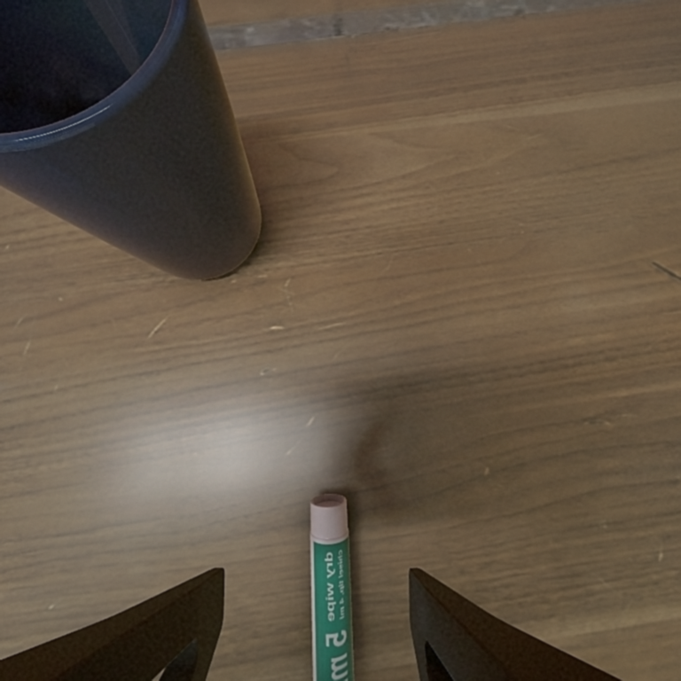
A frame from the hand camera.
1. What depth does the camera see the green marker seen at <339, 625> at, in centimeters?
12.8cm
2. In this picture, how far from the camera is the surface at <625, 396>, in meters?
0.161m
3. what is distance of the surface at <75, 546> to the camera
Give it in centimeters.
14.6cm
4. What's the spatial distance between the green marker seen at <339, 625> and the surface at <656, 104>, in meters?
0.341m
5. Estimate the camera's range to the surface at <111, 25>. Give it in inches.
4.1in
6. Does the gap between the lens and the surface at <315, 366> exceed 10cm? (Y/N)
Y
